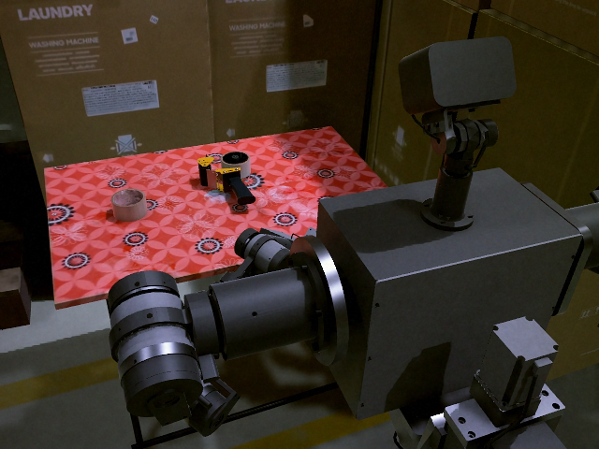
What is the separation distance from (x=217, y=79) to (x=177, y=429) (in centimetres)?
119.6

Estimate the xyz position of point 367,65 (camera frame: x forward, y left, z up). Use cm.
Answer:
(227.2, -26.3, 61.6)

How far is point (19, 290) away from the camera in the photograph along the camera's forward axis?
213.9 cm

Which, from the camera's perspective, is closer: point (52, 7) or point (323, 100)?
point (52, 7)

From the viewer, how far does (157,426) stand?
6.200 feet

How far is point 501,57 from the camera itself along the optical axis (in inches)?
25.74

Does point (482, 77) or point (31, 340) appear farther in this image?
point (31, 340)

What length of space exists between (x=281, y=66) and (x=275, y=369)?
1.10 m

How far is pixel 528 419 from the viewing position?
68.9cm

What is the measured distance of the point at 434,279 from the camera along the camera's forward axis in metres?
0.67

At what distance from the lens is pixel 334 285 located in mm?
675

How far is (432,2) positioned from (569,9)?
0.54 metres

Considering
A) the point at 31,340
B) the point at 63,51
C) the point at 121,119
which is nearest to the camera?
the point at 63,51

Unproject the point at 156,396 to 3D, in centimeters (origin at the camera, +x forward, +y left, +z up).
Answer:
(62.5, 15.2, -18.3)

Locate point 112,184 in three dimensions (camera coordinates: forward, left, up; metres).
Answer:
(1.663, 0.531, 0.113)

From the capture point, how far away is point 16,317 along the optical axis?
7.196 ft

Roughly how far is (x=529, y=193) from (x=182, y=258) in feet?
2.81

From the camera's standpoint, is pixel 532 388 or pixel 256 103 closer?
pixel 532 388

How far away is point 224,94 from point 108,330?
99.1 centimetres

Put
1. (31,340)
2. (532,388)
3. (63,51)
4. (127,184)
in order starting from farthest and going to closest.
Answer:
(31,340) > (63,51) > (127,184) > (532,388)

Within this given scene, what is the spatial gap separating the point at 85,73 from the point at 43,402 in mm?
1095

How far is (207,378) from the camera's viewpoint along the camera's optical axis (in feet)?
2.16

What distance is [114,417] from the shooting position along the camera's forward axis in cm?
191.0
